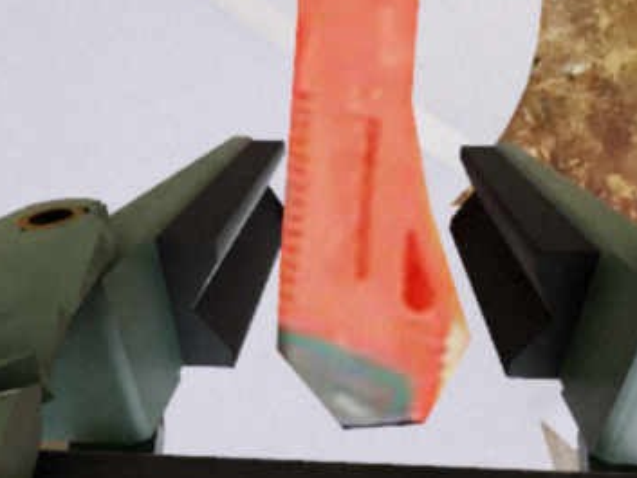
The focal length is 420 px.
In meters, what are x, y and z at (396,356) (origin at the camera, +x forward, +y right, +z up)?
(0.092, 0.018, -0.026)

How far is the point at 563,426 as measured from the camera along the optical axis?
17.9 centimetres

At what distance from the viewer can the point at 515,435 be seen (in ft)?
0.681

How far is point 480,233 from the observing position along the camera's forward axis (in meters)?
0.083

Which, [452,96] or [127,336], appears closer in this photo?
[127,336]

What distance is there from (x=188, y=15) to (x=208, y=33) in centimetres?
1.5

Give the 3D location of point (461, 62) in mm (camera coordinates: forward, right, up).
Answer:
(220, 77, 95)

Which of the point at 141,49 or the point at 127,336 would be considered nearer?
the point at 127,336

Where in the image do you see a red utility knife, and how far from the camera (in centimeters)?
(354, 125), 9.6 centimeters

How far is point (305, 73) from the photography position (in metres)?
0.099

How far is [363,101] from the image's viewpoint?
9.6 centimetres

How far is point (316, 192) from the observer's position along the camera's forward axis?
97 millimetres

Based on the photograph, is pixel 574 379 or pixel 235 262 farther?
pixel 235 262

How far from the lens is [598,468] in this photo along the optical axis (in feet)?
0.156

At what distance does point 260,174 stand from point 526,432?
20.8cm

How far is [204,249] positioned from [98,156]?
21.7 centimetres

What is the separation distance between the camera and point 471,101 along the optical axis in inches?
8.59

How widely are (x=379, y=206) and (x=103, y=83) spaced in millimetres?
210
